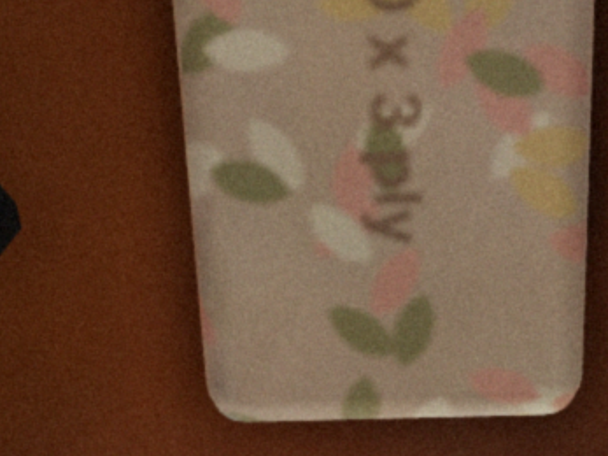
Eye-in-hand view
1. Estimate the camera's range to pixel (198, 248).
0.140 m.
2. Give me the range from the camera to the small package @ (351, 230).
0.135 m.
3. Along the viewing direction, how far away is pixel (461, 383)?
0.140 m.
